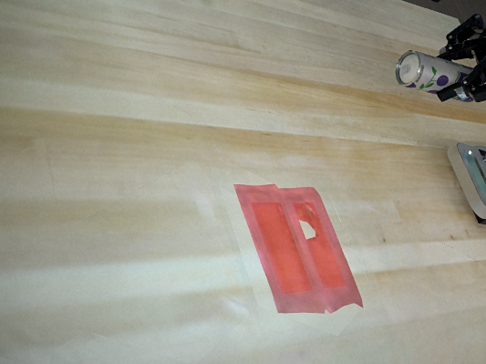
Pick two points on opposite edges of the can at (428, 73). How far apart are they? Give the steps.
True span ~ 8.9 cm
Endpoints: (396, 64), (455, 82)
Span in the image = sqrt((455 - 396)**2 + (82 - 64)**2) = 62 px
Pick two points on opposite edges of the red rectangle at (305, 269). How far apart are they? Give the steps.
True span ~ 21.4 cm
Endpoints: (271, 168), (329, 338)
Span in the image = sqrt((329 - 271)**2 + (338 - 168)**2) = 180 px
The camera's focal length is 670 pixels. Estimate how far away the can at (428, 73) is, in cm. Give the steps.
Distance = focal length * true span / span in the image = 670 * 8.9 / 62 = 96.2 cm
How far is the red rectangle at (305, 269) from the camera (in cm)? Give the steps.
Distance = focal length * true span / span in the image = 670 * 21.4 / 180 = 79.7 cm
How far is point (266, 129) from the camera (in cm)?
84.6
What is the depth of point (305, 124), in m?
0.902
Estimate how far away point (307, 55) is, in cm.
100.0
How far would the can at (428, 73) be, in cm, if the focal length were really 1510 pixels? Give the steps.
Distance = focal length * true span / span in the image = 1510 * 8.9 / 62 = 216.8 cm
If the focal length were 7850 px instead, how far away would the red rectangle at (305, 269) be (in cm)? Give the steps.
Distance = focal length * true span / span in the image = 7850 * 21.4 / 180 = 933.3 cm
